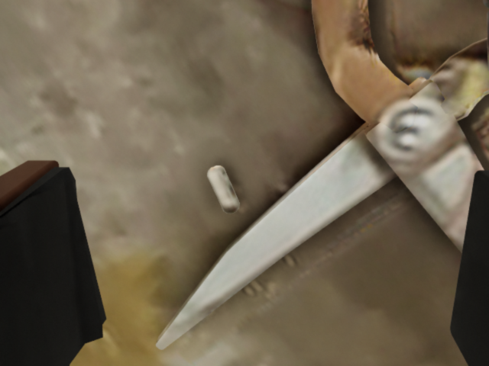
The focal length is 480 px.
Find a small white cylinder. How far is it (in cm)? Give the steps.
Pixel: (225, 188)
Edges: (213, 166), (234, 212)
Size in pixels = √((234 - 213)² + (212 - 166)²) = 51 px
Real size ≈ 1.4 cm
Depth = focal length × real size / size in pixels = 480 × 1.4 / 51 = 13.2 cm
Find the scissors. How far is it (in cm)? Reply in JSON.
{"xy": [416, 151], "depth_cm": 11.9}
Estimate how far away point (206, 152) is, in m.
0.133
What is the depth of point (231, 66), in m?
0.124
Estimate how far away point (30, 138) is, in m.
0.134
